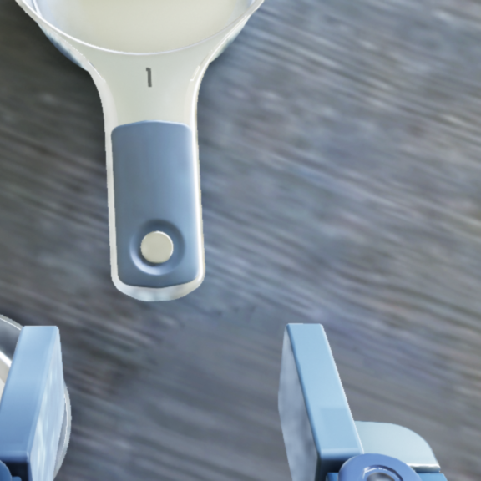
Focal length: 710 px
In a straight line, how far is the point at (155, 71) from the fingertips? 8.5 centimetres
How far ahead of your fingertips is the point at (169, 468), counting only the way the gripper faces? 5.7 centimetres
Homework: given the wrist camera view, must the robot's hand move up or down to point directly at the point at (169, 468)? down
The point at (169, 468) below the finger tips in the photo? yes
